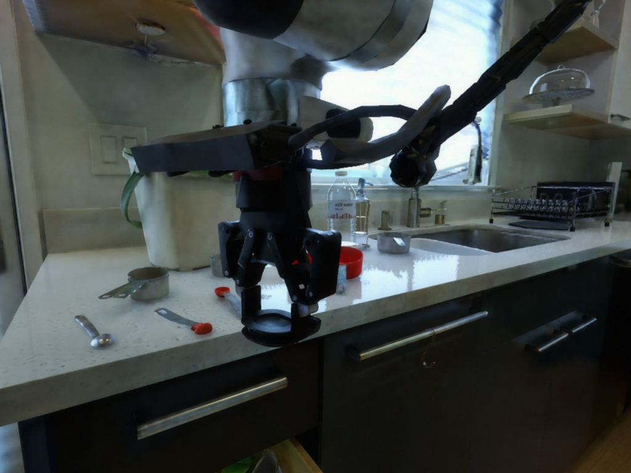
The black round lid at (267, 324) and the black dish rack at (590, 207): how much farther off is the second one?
120.1 cm
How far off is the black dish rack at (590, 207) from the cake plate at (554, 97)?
58.0 cm
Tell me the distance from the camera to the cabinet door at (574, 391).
112.5 cm
